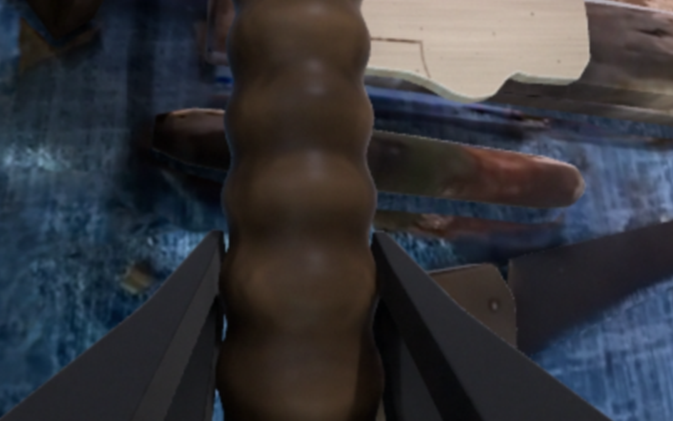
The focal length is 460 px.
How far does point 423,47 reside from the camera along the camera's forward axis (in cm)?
31.3

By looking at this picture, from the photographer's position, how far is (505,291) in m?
0.353

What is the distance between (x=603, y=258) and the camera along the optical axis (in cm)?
40.6

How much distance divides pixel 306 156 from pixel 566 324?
350 mm

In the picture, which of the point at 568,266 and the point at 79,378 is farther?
the point at 568,266

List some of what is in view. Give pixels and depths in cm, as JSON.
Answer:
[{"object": "handsaw", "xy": [643, 268], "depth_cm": 42.1}, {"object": "rounded wooden stick", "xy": [503, 174], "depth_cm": 34.2}]

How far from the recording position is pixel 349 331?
0.092 meters

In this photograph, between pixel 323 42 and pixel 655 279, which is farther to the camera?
pixel 655 279

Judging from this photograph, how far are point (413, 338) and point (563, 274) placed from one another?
0.346 m

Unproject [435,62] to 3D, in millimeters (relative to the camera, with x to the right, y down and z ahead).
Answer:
(63, -99, 314)

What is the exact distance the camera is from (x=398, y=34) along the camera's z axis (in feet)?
1.011

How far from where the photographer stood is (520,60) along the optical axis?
336 mm

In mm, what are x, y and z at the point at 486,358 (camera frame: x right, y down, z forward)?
(19, 19, 67)

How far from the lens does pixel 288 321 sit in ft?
0.286

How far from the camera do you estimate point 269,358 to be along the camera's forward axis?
0.284ft

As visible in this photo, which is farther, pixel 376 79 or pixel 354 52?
pixel 376 79

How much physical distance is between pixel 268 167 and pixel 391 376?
0.157ft

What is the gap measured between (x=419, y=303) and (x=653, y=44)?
42.7 centimetres
